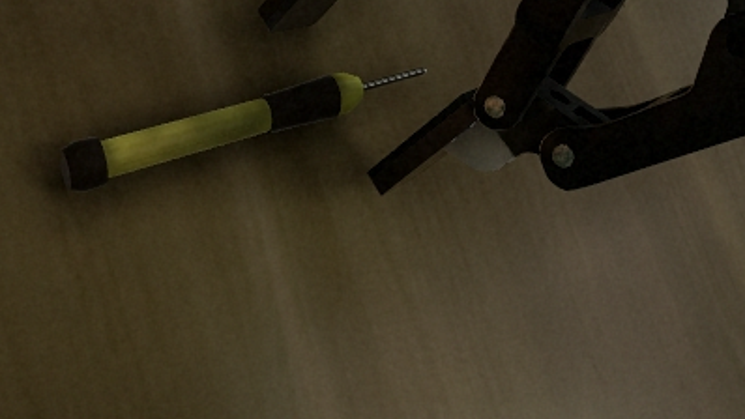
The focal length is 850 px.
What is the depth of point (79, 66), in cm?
21.5
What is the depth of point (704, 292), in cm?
29.1
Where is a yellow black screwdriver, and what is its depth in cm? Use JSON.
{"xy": [92, 161], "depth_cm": 19.6}
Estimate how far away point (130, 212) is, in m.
0.209
